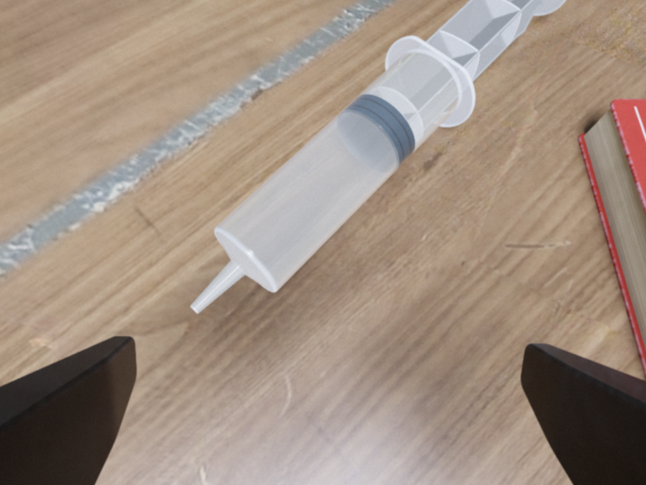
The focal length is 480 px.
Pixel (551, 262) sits 28.7 cm from the camera.
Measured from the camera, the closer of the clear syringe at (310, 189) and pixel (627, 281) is the clear syringe at (310, 189).
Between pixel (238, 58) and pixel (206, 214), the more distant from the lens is pixel (238, 58).
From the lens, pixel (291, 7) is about 35.2 cm away.
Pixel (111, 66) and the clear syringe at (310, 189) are 19.1 cm apart.
